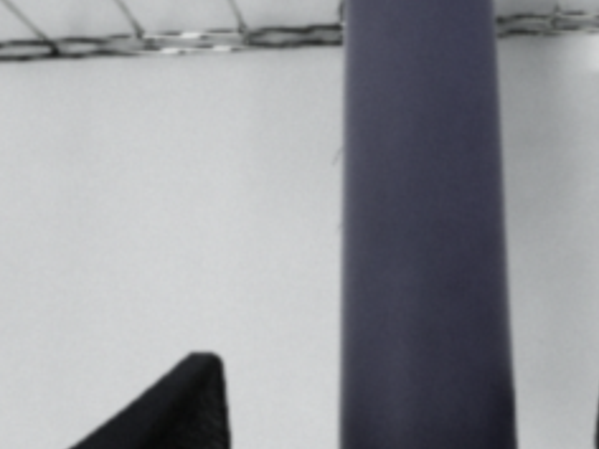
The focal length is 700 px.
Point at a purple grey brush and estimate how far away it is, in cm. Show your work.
Location: (402, 107)
Edge pixels: (340, 261), (507, 261)
Span in pixels = 507 - 340 = 167 px
Actual span: about 2.7 cm
Depth = focal length * actual span / span in pixels = 700 * 2.7 / 167 = 11.3 cm
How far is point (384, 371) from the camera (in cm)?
10.6
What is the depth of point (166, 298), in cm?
25.8
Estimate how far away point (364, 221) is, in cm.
11.4
